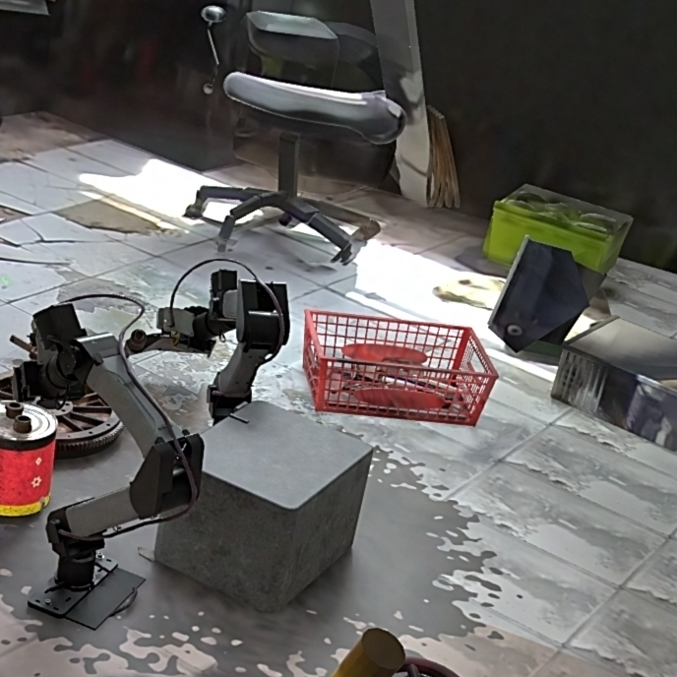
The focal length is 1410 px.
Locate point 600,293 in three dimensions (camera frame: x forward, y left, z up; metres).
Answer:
(4.005, -0.730, 0.123)

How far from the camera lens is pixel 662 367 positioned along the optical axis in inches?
133.00

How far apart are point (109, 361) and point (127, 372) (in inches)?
1.41

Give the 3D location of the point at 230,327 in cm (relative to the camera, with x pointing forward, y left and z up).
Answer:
(295.8, 22.6, 2.4)

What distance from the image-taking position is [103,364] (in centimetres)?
217.1

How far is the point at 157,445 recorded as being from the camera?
209.2 cm

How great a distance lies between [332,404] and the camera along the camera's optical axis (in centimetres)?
317.7

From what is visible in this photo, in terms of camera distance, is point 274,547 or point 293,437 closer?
point 274,547

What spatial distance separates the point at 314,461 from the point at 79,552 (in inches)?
17.59

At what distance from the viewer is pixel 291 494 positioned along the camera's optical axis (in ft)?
7.764

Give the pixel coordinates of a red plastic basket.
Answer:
(414, 399)

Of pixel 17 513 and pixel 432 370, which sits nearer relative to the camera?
pixel 17 513

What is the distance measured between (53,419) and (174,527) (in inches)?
12.70

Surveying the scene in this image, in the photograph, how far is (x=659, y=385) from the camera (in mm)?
3272

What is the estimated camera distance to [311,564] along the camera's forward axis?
2.482m

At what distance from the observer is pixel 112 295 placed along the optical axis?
2323 mm

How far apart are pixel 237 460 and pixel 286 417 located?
20.8 centimetres
